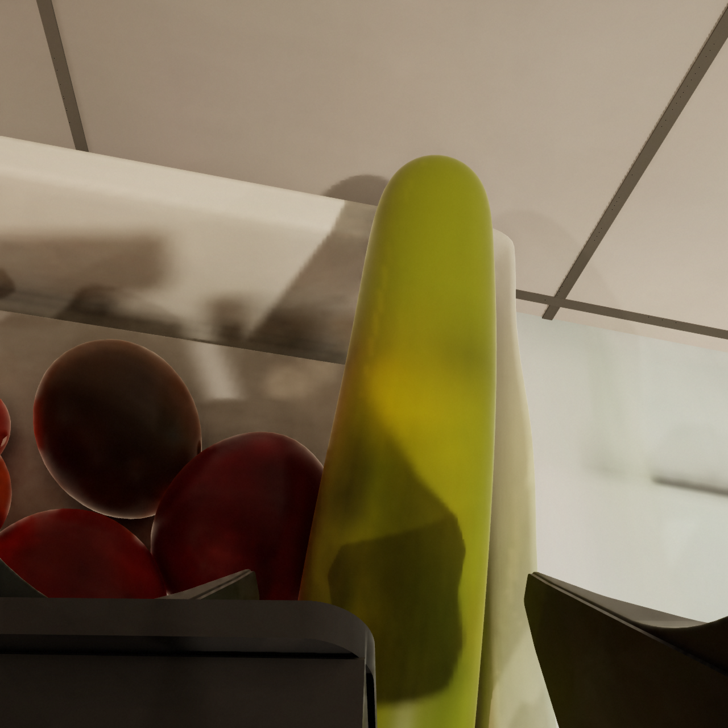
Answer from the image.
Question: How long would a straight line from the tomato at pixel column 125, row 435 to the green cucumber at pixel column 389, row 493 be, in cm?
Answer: about 12.8 centimetres

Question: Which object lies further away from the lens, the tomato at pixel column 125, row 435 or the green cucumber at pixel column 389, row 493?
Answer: the tomato

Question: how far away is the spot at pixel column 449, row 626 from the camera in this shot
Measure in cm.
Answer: about 17.9 centimetres

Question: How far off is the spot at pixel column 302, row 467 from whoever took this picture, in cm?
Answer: about 24.4 centimetres

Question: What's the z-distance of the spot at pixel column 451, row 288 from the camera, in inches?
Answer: about 9.0 inches

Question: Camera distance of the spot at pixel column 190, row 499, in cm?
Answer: about 23.1 centimetres

